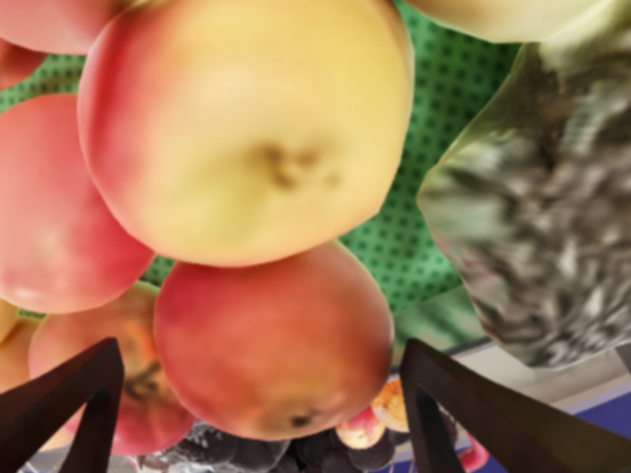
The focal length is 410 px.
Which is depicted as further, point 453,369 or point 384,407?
point 384,407

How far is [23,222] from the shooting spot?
0.087 meters

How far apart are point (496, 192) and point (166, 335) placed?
0.088 m

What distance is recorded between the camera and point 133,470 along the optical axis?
154.2cm

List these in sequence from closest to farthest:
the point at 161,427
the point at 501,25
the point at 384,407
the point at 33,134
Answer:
the point at 501,25, the point at 33,134, the point at 161,427, the point at 384,407

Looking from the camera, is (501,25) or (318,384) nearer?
(501,25)

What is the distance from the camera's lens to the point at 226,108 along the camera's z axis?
6.1 cm

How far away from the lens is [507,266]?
0.275 feet

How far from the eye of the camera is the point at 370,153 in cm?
7.6

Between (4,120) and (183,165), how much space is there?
75mm

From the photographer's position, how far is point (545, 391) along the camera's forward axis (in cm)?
118.7

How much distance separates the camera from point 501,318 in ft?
0.282

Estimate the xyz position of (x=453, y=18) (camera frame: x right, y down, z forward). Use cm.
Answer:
(2.7, -4.1, 6.8)

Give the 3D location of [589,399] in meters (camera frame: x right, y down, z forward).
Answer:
(0.861, 0.485, 1.016)

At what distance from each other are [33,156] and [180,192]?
2.18 inches

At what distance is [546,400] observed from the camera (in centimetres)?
115.0

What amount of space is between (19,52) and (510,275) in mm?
144
